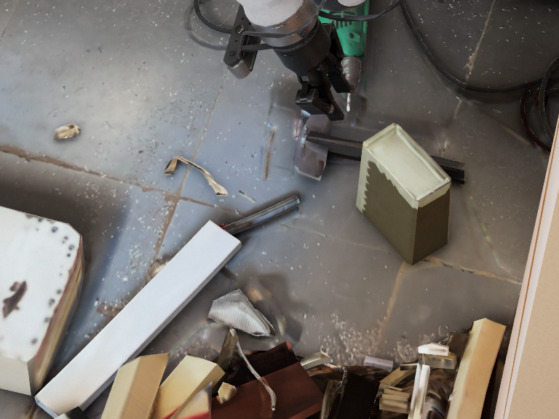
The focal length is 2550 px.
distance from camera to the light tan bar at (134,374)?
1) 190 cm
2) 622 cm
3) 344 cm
3
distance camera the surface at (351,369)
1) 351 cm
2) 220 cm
1
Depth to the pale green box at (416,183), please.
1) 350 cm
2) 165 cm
1
